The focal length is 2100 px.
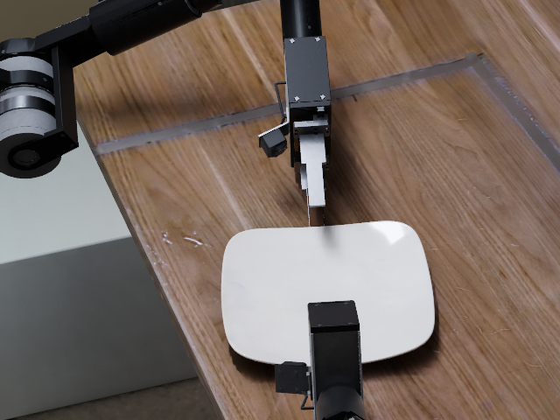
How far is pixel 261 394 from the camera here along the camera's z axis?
6.685 ft

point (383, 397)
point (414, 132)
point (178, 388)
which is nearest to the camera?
point (383, 397)

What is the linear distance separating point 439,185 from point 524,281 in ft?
0.589

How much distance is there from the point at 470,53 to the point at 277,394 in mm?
605

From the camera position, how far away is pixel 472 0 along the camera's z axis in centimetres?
255.1

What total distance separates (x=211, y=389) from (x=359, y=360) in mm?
241

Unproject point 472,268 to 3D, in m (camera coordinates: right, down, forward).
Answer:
(0.200, 0.060, 2.169)

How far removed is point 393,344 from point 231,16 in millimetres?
635

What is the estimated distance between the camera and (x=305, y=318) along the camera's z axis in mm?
2110

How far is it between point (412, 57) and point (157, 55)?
302 mm

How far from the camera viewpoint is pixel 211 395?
2.050 metres

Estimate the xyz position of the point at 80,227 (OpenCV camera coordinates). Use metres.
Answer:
(-0.296, 0.025, 3.118)

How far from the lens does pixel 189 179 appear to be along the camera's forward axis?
2302mm

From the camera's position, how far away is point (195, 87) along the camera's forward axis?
243.6 centimetres

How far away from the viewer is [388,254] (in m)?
2.168

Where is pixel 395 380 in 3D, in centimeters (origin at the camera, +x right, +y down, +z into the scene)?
(11.2, 16.6, 204.5)

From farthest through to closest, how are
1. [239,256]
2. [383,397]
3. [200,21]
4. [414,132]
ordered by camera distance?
[200,21], [414,132], [239,256], [383,397]

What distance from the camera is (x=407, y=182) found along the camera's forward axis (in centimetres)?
228.3

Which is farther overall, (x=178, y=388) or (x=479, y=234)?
(x=178, y=388)

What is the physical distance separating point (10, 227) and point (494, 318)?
1.193 meters

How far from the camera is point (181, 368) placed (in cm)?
329.2

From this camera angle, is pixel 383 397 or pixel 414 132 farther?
pixel 414 132

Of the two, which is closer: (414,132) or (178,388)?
(414,132)
